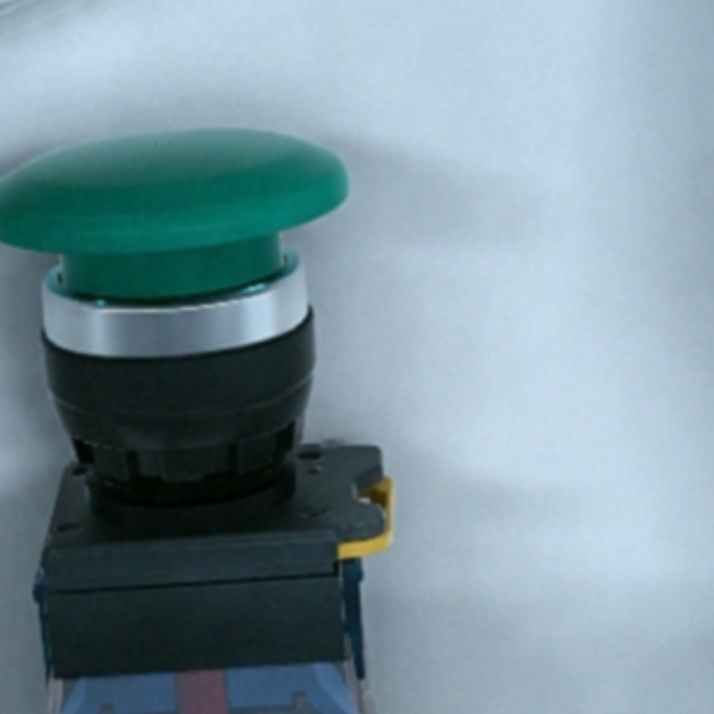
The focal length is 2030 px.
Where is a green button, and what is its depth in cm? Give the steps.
Location: (218, 625)
Endpoints: (51, 521), (395, 487)
Span in the image = √((395 - 51)² + (521 - 487)²) = 346 px
Real span ≈ 3.9 cm
Depth = focal length × real span / span in the image = 2030 × 3.9 / 346 = 22.9 cm
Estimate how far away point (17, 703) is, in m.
0.247
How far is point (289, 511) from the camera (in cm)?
21.5
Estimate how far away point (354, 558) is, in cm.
22.3
